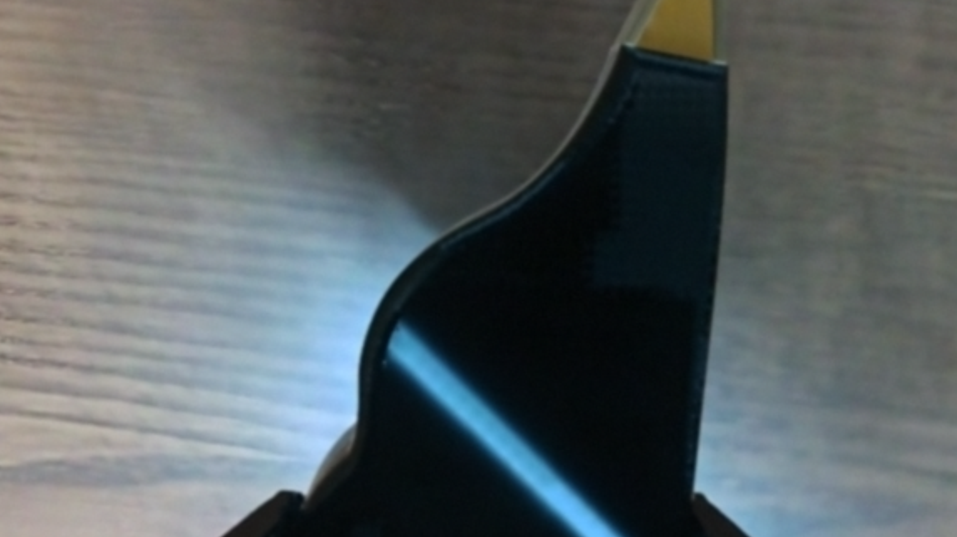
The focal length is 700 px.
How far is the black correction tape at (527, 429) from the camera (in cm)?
7.3
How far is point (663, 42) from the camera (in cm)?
6.9
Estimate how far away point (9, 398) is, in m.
0.178
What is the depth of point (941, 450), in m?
0.172
